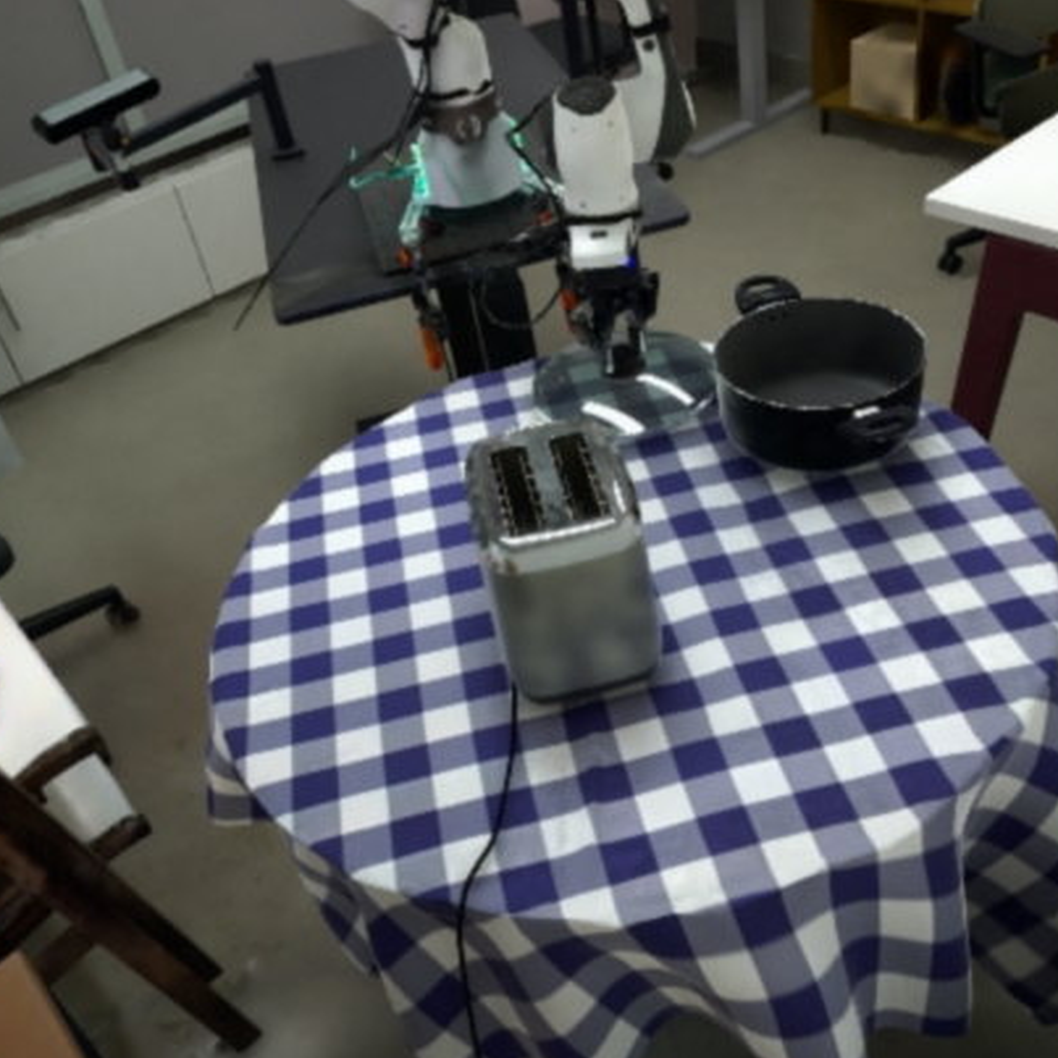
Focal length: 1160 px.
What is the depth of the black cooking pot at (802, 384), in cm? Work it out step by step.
Physical span ~ 25.4 cm
Edge pixels: (714, 354), (920, 412)
Span in the image = sqrt((920 - 714)**2 + (412 - 354)**2) = 214 px
Distance = focal length * physical span / span in the image = 1160 * 25.4 / 214 = 137.7 cm
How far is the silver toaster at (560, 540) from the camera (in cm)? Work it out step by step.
Physical span ~ 27.0 cm
Edge pixels: (535, 425), (595, 695)
Span in the image = sqrt((595 - 535)**2 + (695 - 425)**2) = 277 px
Distance = focal length * physical span / span in the image = 1160 * 27.0 / 277 = 113.1 cm
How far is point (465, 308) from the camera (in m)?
2.616
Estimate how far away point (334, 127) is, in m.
2.142
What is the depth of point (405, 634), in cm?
122.1
